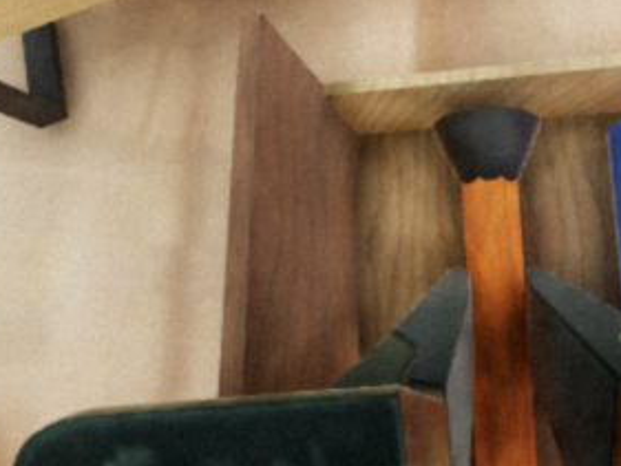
Looking at this photo, would you say the surface at [180, 336] is nearer to the camera than the surface at [511, 16]?

Nope.

Which lies at a shorter distance from the camera: the surface at [204, 224] or the surface at [434, 372]?

The surface at [434, 372].

Determine whether the surface at [228, 107] or the surface at [396, 292] is closer to the camera.

The surface at [396, 292].

Distance of the surface at [49, 237] from the lens, in cm?

17.3 centimeters.

What's the straight distance from the surface at [434, 372] over to the surface at [180, 336], in cm?

10.1 centimeters.

Tell me how far it is between the surface at [204, 224] and the surface at [228, 107]. Give it in cm.

3.5 centimeters.

